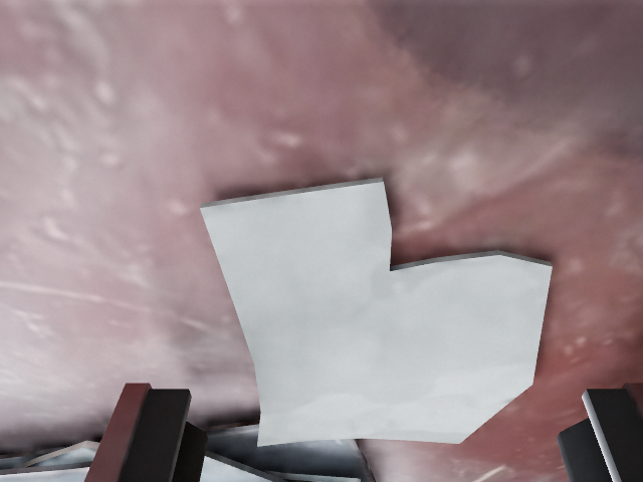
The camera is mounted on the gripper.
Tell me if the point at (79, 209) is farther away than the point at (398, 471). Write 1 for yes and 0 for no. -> 0
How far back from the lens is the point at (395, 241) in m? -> Somewhere near 0.082 meters.
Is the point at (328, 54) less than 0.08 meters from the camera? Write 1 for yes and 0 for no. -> 1
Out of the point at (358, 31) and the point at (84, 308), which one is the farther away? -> The point at (84, 308) is deeper.
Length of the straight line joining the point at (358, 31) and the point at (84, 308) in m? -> It comes to 0.071 meters.
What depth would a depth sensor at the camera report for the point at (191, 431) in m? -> I'd estimate 0.106 meters.
